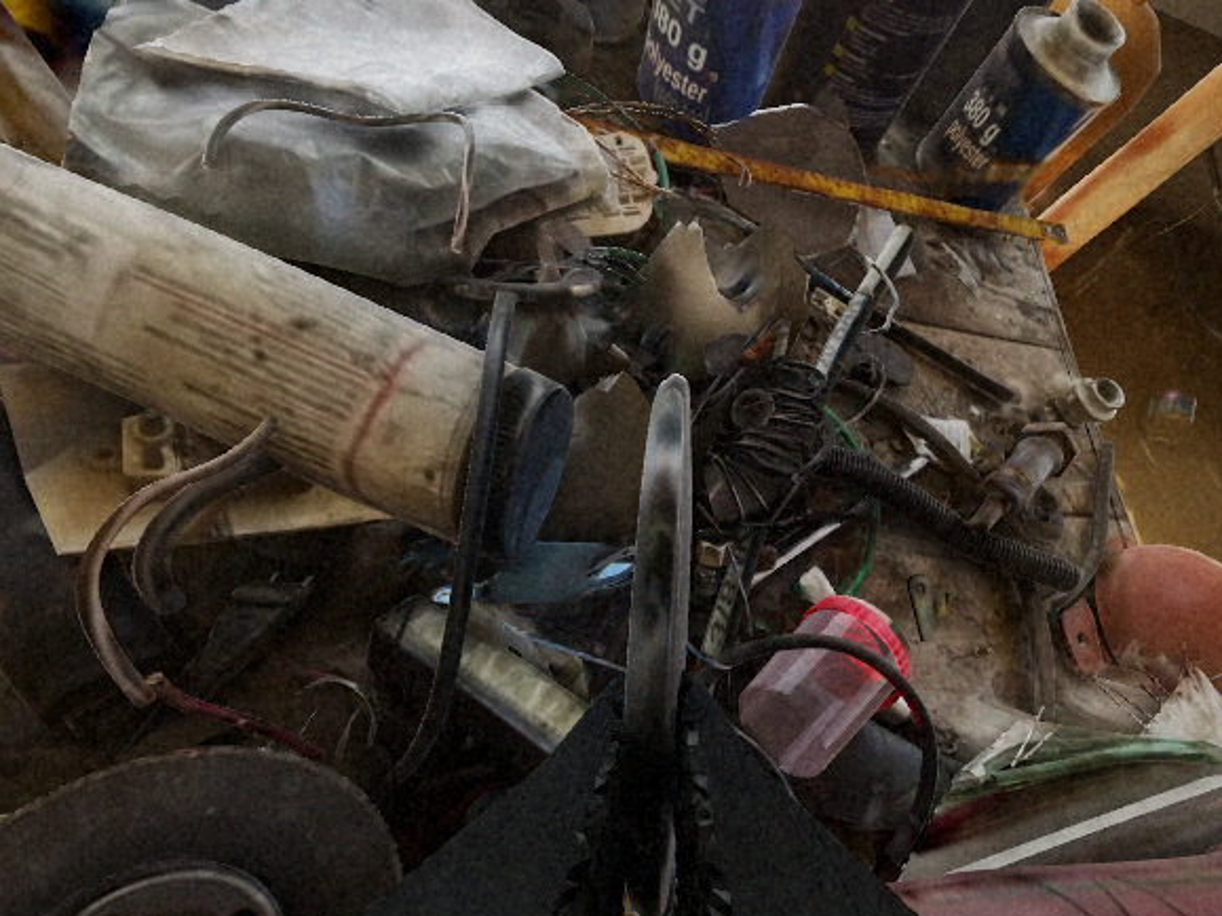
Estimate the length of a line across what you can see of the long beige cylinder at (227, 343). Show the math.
Physical size ≈ 5.2 cm
Edges: (190, 427), (267, 255)
Apparent size = √((267 − 190)² + (427 − 255)²) = 188 px
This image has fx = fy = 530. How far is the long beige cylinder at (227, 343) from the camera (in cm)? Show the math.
Distance = focal length × physical size ÷ apparent size = 530 × 5.2 ÷ 188 = 14.7 cm
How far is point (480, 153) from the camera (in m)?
0.215
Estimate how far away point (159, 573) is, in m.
0.126
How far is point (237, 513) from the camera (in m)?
0.183
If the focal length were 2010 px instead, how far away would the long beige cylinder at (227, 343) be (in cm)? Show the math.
Distance = focal length × physical size ÷ apparent size = 2010 × 5.2 ÷ 188 = 55.6 cm
